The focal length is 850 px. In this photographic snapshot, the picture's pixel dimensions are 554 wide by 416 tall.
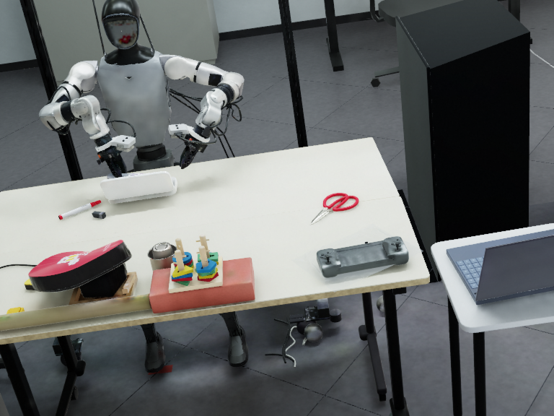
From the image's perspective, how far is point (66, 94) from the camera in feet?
8.337

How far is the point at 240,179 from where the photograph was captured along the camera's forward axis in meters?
2.524

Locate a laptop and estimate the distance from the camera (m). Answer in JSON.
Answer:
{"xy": [532, 260], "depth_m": 1.988}

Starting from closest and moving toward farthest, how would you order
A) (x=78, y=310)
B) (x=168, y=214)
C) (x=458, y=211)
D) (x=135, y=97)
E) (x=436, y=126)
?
(x=78, y=310)
(x=168, y=214)
(x=135, y=97)
(x=436, y=126)
(x=458, y=211)

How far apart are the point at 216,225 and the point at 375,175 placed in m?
0.484

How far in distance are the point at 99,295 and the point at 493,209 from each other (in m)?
1.792

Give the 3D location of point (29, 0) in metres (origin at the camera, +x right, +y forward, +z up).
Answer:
(-0.929, 3.169, 0.777)

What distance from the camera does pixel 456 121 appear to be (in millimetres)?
3001

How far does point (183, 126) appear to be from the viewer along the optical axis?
2466mm

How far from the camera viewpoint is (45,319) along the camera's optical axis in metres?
1.976

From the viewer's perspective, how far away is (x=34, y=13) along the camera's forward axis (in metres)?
3.206

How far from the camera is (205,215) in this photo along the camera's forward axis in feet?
7.736

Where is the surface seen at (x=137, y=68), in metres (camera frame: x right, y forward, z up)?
(-0.428, 2.591, 0.426)

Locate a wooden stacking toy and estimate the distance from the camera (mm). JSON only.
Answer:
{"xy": [216, 281], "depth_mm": 1944}

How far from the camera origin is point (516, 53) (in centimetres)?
303.4

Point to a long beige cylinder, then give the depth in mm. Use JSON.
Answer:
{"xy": [94, 307], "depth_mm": 1974}

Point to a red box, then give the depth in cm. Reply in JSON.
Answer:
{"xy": [232, 288], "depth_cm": 194.6}

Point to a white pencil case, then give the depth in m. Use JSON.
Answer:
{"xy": [112, 186], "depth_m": 2.432}

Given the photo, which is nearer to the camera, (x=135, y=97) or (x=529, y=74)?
(x=135, y=97)

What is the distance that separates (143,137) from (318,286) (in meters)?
0.992

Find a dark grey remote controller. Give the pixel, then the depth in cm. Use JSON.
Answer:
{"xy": [389, 249], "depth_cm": 200.6}

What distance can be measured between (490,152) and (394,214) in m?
1.074

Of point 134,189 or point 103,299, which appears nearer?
point 103,299
